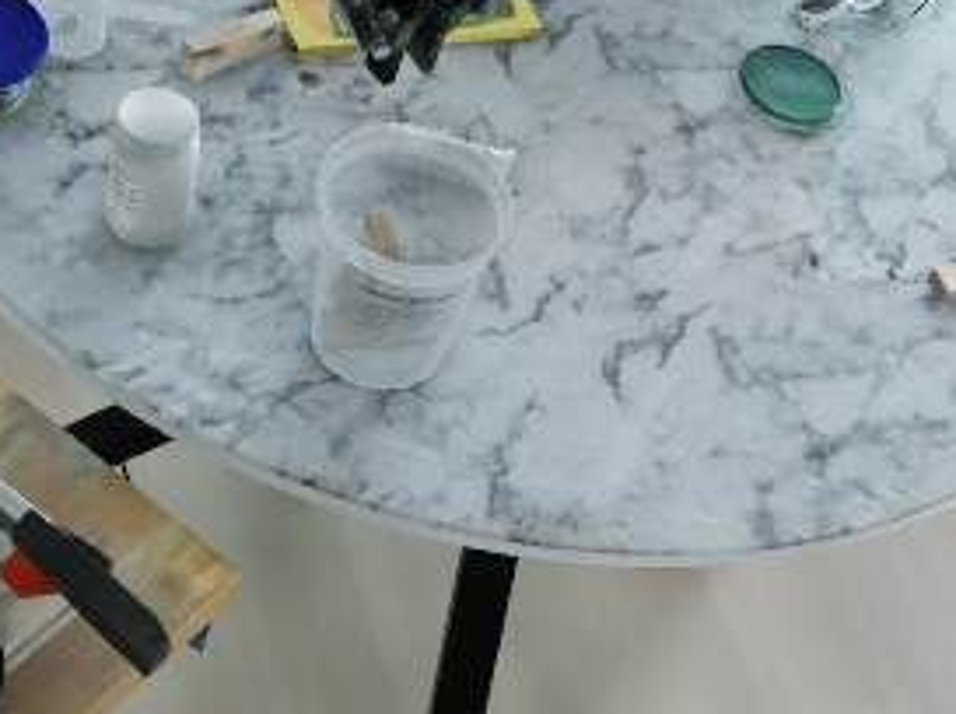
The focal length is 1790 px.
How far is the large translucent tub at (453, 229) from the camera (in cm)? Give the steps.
True span ≈ 16.2 cm
Edges: (409, 384), (416, 126)
Span in pixels = √((416 − 409)² + (384 − 126)²) = 258 px
Distance = focal length × true span / span in pixels = 1790 × 16.2 / 258 = 112.4 cm
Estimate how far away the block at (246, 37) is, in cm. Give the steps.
True span ≈ 7.7 cm
Edges: (182, 63), (283, 23)
Span in pixels = √((283 − 182)² + (63 − 23)²) = 109 px
Distance = focal length × true span / span in pixels = 1790 × 7.7 / 109 = 126.4 cm
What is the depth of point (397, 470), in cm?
109.4
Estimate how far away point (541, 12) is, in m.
1.39
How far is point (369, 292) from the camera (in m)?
1.04
